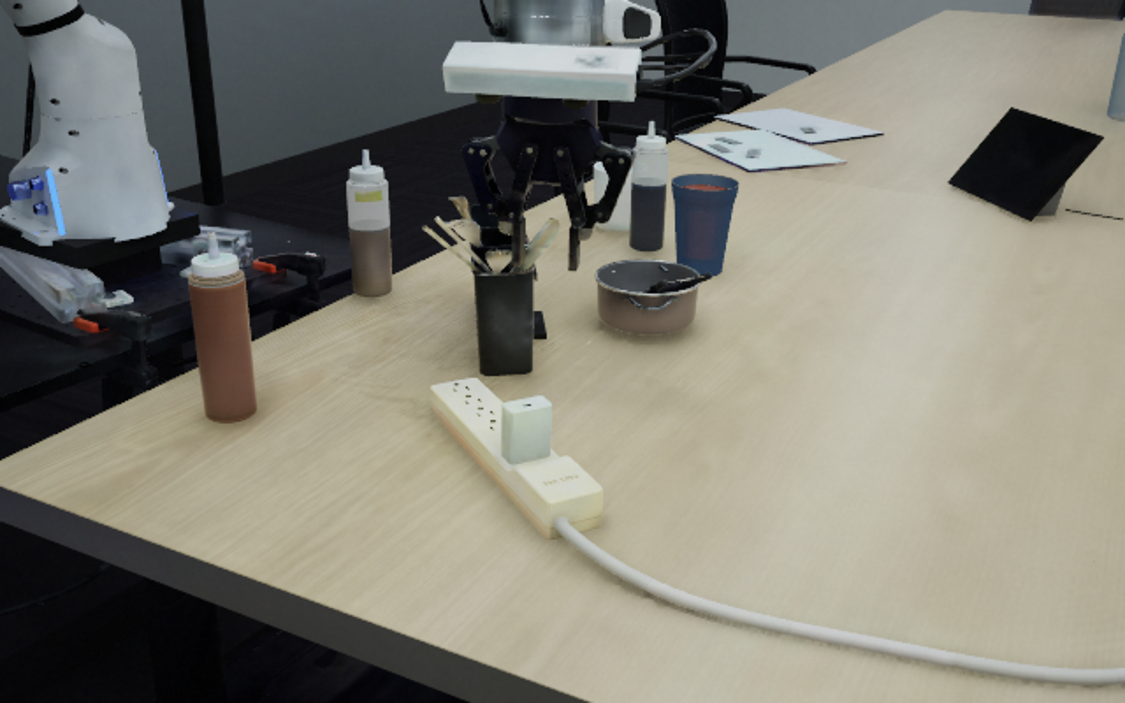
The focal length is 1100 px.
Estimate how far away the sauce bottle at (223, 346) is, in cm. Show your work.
Real span ≈ 4.7 cm
Edge pixels: (197, 349), (251, 344)
Apparent span = sqrt((251 - 197)^2 + (349 - 344)^2) = 54 px
Depth = focal length * real span / apparent span = 1100 * 4.7 / 54 = 95.7 cm
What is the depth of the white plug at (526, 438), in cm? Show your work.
Real span ≈ 5.2 cm
Edge pixels: (526, 399), (526, 462)
Apparent span = 462 - 399 = 63 px
Depth = focal length * real span / apparent span = 1100 * 5.2 / 63 = 90.8 cm
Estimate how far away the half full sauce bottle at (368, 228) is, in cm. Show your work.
Real span ≈ 13.9 cm
Edge pixels: (366, 183), (372, 296)
Apparent span = sqrt((372 - 366)^2 + (296 - 183)^2) = 113 px
Depth = focal length * real span / apparent span = 1100 * 13.9 / 113 = 135.3 cm
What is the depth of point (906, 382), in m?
1.128
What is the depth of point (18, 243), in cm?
130.0
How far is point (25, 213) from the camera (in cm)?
132.6
